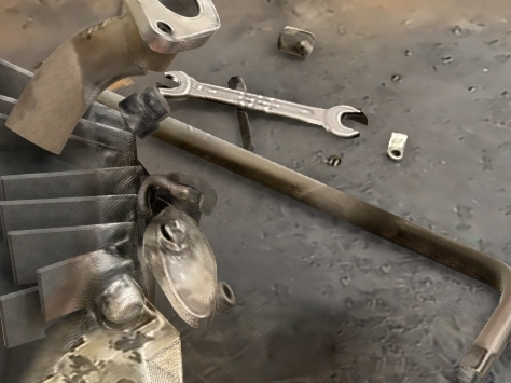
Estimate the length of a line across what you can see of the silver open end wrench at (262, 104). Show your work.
Actual span: about 9.9 cm
Endpoints: (156, 83), (341, 121)
Apparent span = sqrt((341 - 156)^2 + (121 - 83)^2) = 189 px
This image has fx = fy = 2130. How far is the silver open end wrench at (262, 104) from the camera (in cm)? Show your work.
Depth = focal length * actual span / apparent span = 2130 * 9.9 / 189 = 111.6 cm
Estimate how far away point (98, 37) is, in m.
0.92
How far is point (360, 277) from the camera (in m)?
1.03
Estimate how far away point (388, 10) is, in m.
1.17
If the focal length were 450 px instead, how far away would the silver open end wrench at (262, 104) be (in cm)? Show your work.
Depth = focal length * actual span / apparent span = 450 * 9.9 / 189 = 23.6 cm
